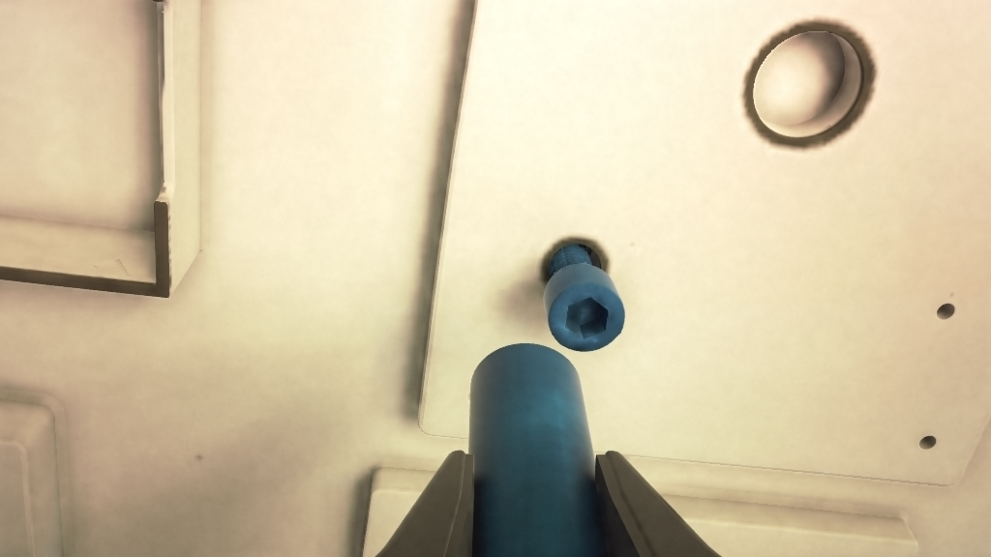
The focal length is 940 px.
claw alignment to the blue screw at x=571, y=301: Right: 7mm, then up: 17mm.
the blue screw at x=571, y=301 approach-axis distance ahead of gripper: 41mm.
